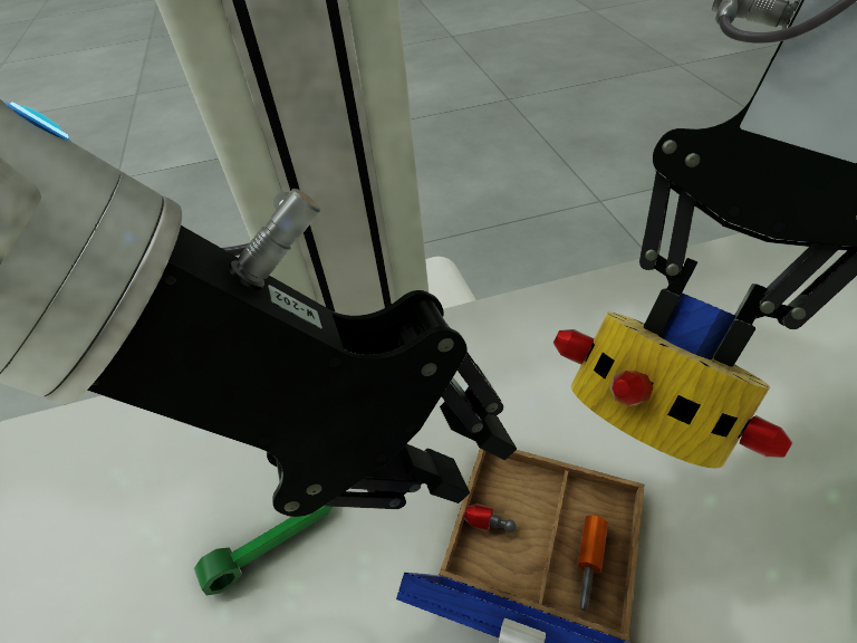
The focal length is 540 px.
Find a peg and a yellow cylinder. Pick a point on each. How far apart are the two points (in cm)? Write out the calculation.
Peg: at (573, 347), depth ~ 23.1 cm
Yellow cylinder: at (702, 425), depth ~ 19.8 cm
Offset across the image ~ 4.7 cm
Depth offset = 23.1 - 19.8 = 3.3 cm
Straight-line distance = sqrt(offset across the image**2 + depth offset**2) = sqrt(4.7**2 + 3.3**2) = 5.7 cm
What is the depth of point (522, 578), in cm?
28.7
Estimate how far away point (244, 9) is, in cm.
45.0
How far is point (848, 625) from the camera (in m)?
0.264
